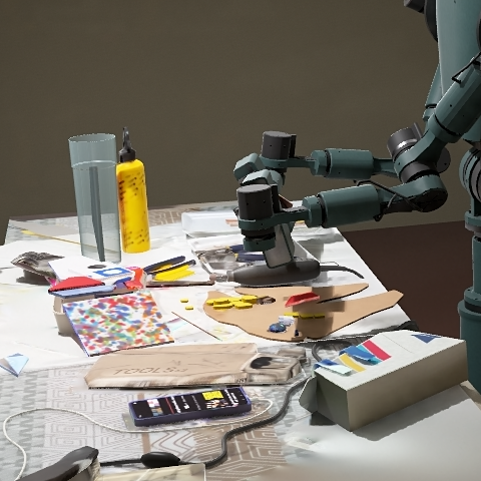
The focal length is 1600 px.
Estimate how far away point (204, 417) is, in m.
2.21
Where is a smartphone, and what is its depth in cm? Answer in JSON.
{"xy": [144, 416], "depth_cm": 219.8}
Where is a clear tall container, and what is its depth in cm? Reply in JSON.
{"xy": [101, 193], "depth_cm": 302.5}
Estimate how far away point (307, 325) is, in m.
2.60
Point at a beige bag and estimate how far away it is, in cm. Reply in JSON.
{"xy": [232, 359], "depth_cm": 240.0}
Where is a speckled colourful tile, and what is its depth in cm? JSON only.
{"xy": [104, 336], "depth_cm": 255.4}
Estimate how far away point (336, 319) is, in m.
2.62
